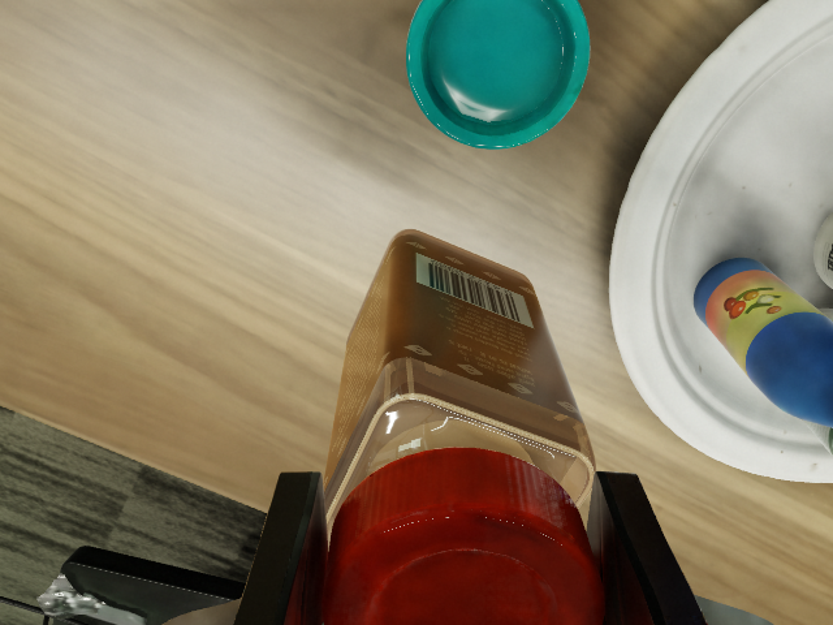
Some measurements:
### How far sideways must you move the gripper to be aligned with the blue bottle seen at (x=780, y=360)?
109 mm to the right

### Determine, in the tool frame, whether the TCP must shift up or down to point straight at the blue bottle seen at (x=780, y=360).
down

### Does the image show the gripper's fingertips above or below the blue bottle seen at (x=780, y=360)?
below

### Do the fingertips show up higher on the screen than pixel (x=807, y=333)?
no

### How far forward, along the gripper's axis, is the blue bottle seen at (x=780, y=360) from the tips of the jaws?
98 mm

